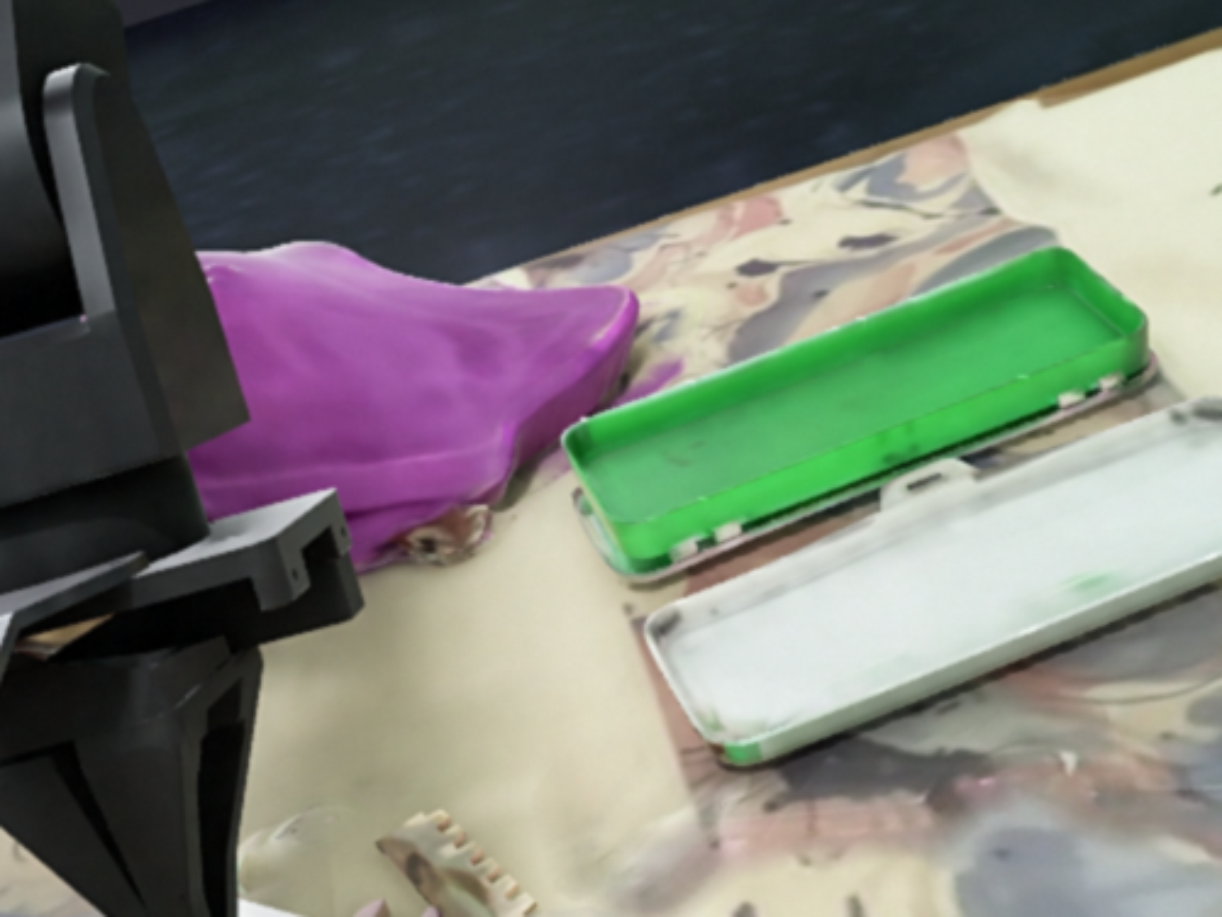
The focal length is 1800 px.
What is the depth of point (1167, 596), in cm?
52.0
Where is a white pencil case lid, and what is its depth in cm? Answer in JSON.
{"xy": [925, 557], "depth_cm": 56.5}
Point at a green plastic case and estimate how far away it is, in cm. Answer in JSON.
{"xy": [1001, 345], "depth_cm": 65.0}
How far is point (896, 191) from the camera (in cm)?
81.0
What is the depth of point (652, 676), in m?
0.56
